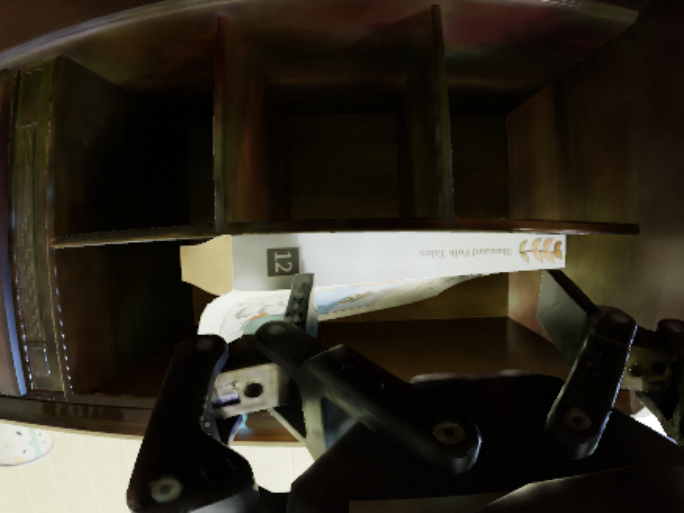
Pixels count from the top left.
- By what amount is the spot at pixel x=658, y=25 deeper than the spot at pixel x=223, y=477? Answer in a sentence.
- The difference in camera distance, the spot at pixel x=658, y=25 minus the spot at pixel x=223, y=477, is 106 mm.
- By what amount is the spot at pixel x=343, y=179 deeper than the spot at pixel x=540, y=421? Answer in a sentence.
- The difference in camera distance, the spot at pixel x=343, y=179 minus the spot at pixel x=540, y=421, is 392 mm.
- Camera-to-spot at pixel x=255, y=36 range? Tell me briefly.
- The depth of the spot at pixel x=255, y=36 is 259 mm.
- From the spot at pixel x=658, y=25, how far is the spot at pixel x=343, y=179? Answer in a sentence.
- A string stretched from the spot at pixel x=658, y=25 to the spot at pixel x=343, y=179 would measure 342 mm.
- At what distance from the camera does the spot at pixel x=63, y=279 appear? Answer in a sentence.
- By my estimate, the spot at pixel x=63, y=279 is 245 mm from the camera.
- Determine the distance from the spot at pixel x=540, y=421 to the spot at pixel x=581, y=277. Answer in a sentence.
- The direct distance between the spot at pixel x=540, y=421 and the spot at pixel x=581, y=277 works out to 261 mm.
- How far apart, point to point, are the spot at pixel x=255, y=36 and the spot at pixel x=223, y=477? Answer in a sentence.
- The segment joining the spot at pixel x=255, y=36 and the spot at pixel x=223, y=477 has a length of 263 mm.
